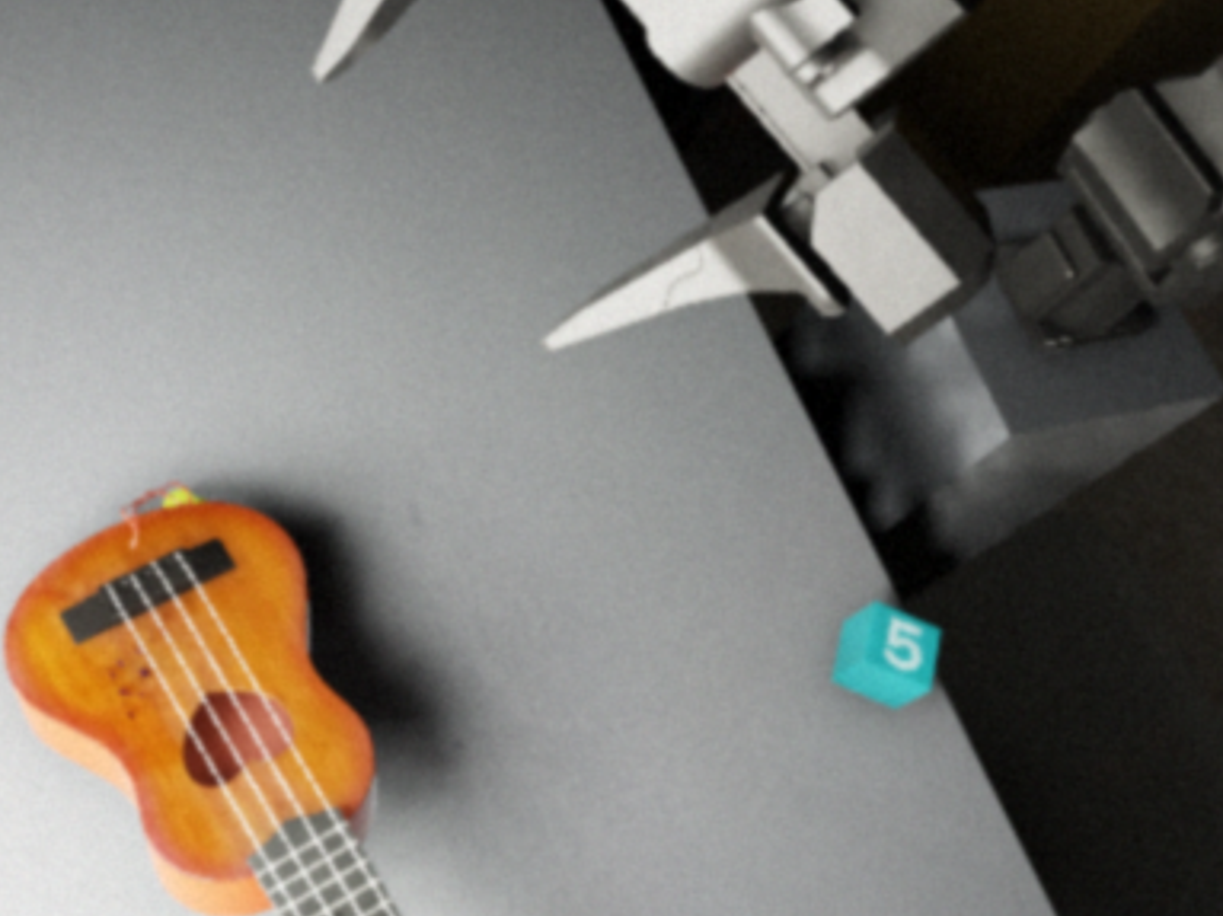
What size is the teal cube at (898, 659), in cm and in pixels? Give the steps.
Actual size ≈ 3.9 cm
Edge pixels: (840, 636), (932, 673)
Apparent size = √((932 - 840)² + (673 - 636)²) = 99 px
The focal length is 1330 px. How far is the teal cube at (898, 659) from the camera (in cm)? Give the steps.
Distance from the camera = focal length × actual size / apparent size = 1330 × 3.9 / 99 = 52.4 cm
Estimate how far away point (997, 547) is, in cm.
121.9
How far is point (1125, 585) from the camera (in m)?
1.226
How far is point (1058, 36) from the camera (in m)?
1.372
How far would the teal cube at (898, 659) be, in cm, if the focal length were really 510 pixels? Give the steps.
Distance from the camera = focal length × actual size / apparent size = 510 × 3.9 / 99 = 20.1 cm
